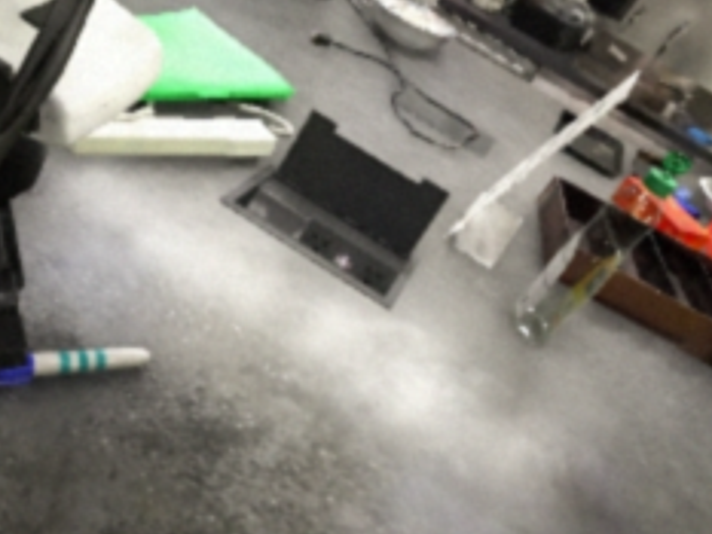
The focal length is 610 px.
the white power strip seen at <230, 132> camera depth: 74.4 centimeters
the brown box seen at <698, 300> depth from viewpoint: 102.8 centimeters
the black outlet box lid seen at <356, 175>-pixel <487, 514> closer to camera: Pixel <487, 514>
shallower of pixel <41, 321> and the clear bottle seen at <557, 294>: Pixel <41, 321>
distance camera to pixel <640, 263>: 106.0 centimeters
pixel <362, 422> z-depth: 53.3 centimeters
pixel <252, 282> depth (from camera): 61.0 centimeters
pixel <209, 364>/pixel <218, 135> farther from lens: Pixel <218, 135>
